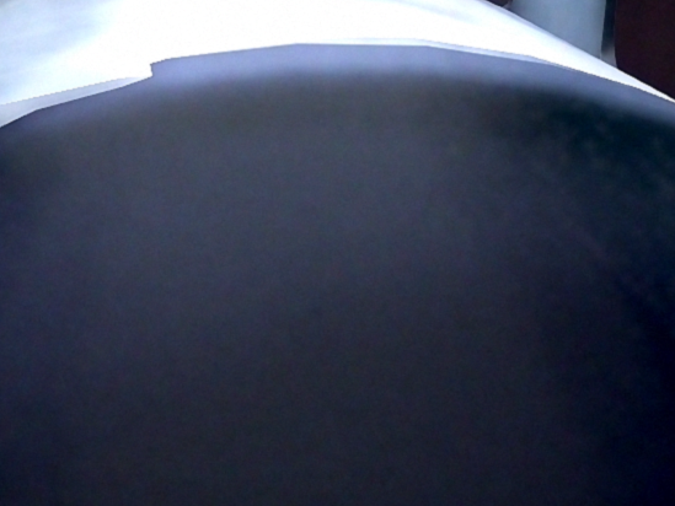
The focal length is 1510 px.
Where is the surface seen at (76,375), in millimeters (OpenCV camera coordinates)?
(-10, 4, 55)

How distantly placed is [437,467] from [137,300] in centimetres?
1.4

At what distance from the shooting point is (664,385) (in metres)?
0.06

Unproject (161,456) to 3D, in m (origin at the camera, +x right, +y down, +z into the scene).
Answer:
(-0.006, 0.007, 0.051)

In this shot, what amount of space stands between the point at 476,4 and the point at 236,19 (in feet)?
0.10

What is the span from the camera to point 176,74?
73 millimetres

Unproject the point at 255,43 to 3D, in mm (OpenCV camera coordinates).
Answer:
(-4, -11, 76)

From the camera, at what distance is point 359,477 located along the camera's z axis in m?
0.05

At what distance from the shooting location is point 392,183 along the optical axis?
64mm

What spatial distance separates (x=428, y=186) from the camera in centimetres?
6.4

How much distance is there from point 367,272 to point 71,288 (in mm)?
12

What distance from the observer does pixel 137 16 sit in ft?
0.28

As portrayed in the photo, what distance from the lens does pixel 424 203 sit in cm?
6.3

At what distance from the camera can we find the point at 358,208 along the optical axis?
62 millimetres

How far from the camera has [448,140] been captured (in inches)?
2.65

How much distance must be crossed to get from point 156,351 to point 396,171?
1.5cm
